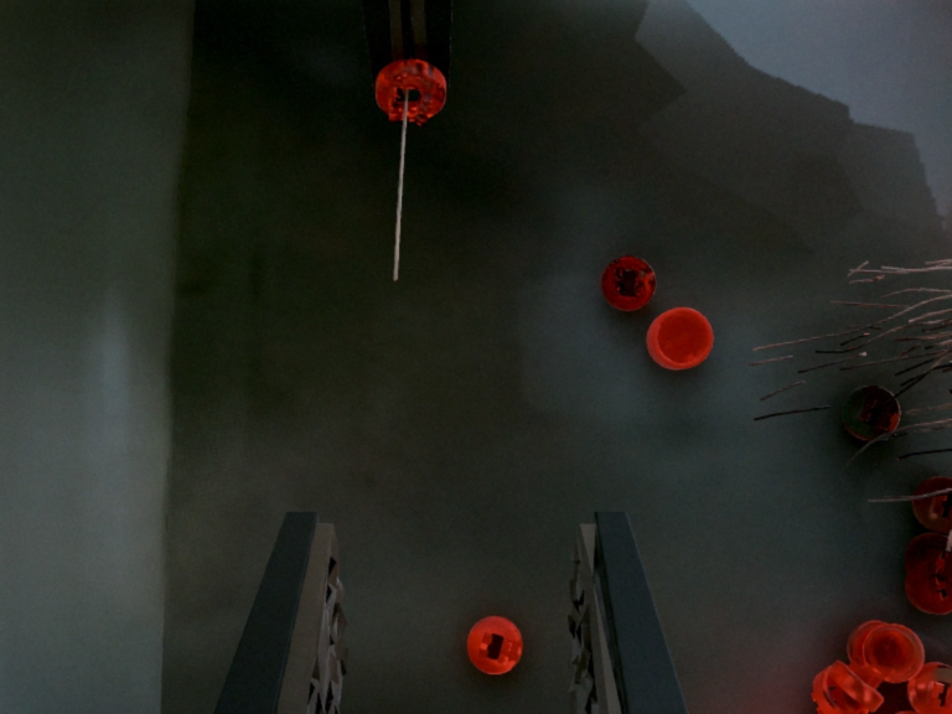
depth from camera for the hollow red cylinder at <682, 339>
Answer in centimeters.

27.0

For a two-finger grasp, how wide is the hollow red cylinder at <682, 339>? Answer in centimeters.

1.5

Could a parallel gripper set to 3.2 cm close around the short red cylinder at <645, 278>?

yep

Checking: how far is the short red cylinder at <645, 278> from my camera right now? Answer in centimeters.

26.7

